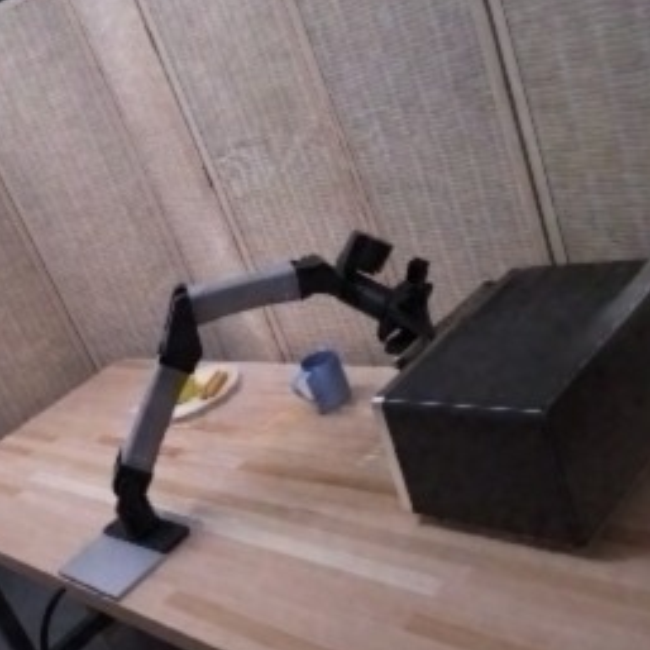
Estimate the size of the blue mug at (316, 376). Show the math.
Real size ≈ 11.9 cm
Opposite edges: (309, 356), (330, 409)
Size in pixels = sqrt((330 - 309)^2 + (409 - 356)^2) = 57 px
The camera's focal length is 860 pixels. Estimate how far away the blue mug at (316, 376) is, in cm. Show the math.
Depth = focal length * real size / size in pixels = 860 * 11.9 / 57 = 179.5 cm
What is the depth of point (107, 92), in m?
2.265
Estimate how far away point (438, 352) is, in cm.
125.5
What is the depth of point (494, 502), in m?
1.141
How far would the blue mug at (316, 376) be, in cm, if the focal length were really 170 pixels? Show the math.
Depth = focal length * real size / size in pixels = 170 * 11.9 / 57 = 35.5 cm
